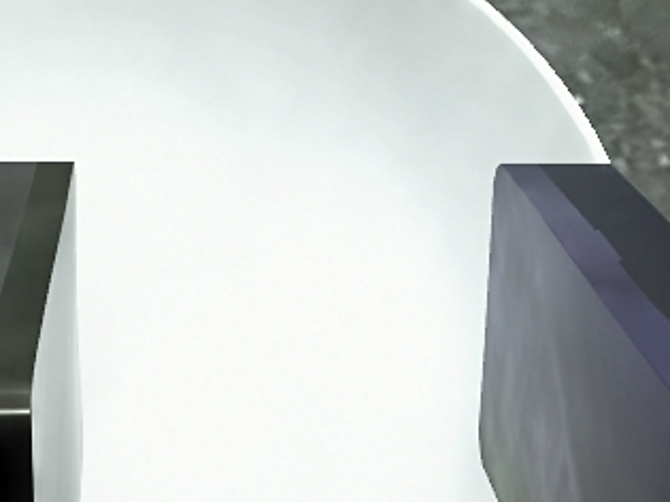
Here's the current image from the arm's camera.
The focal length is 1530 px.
Compute the depth of the spot at x=249, y=330 in camera coordinates. Use centimeters. 30.9
Is the spot at x=52, y=211 less than 3.6 cm out from the lens? no
is the spot at x=337, y=35 closer than 20 cm to the camera no
Looking at this photo, what's the depth of the spot at x=67, y=126? Use centimeters. 32.3
what's the real distance the spot at x=188, y=486 to the spot at x=262, y=218
Use centimeters. 6.3
distance camera the spot at x=630, y=79
Use centimeters. 38.0
Estimate, in the real 3D scene, the distance from the spot at x=52, y=211 to the spot at x=67, y=126. Use centimeters. 23.9
